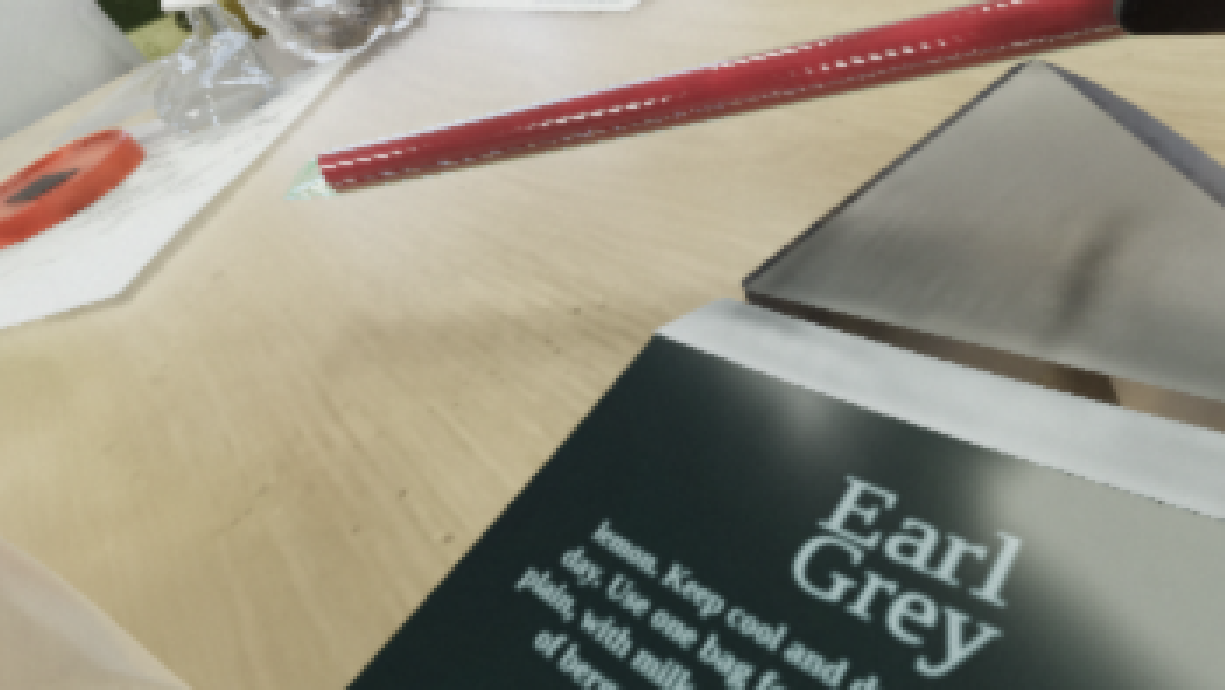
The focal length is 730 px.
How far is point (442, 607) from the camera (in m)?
0.062
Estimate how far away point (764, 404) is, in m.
0.068
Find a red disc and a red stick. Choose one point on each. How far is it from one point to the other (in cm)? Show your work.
Red disc: pixel (68, 176), depth ~ 40.3 cm
Red stick: pixel (887, 54), depth ~ 13.7 cm
Difference in the image plane ~ 39.2 cm
Depth difference = 40.3 - 13.7 = 26.6 cm
Straight-line distance = sqrt(difference in the image plane**2 + depth difference**2) = sqrt(39.2**2 + 26.6**2) = 47.4 cm
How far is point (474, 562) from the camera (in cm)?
6.4
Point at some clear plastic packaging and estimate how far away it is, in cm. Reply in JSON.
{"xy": [187, 85], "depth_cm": 43.1}
